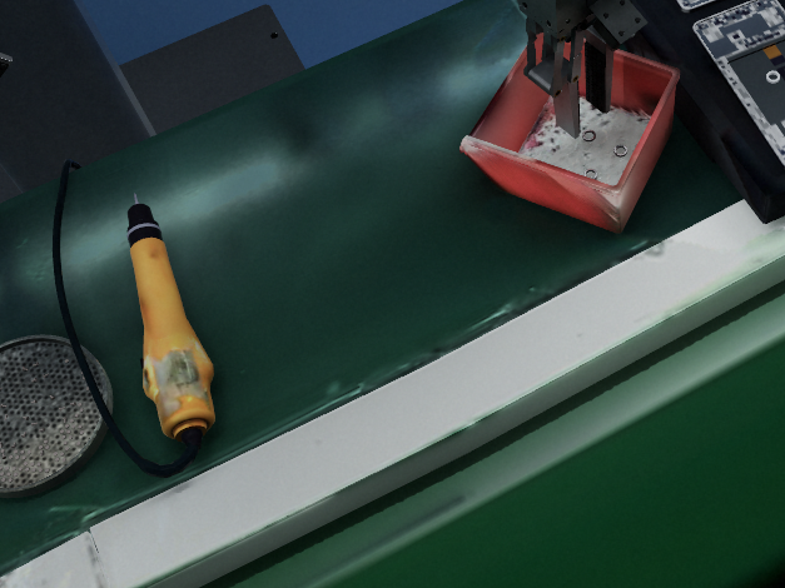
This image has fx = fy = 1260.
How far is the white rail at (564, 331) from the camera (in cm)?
96.5
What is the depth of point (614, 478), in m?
0.93
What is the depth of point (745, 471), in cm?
93.0
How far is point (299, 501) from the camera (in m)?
0.88
